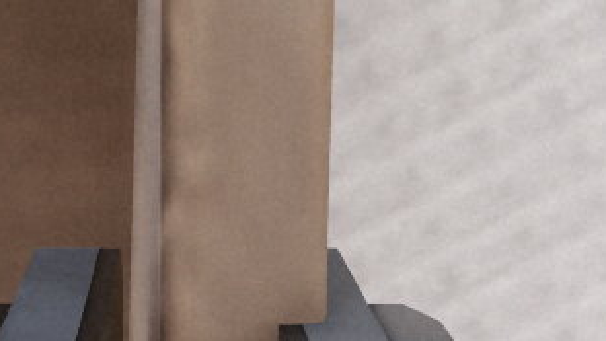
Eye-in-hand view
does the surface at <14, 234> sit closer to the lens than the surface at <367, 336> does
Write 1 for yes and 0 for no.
0
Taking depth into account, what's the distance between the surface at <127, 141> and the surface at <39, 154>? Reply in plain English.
Close to 1.2 cm.
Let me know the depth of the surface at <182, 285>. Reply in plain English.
The surface at <182, 285> sits about 10.2 cm away.
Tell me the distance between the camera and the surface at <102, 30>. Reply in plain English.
Somewhere near 21.0 cm.
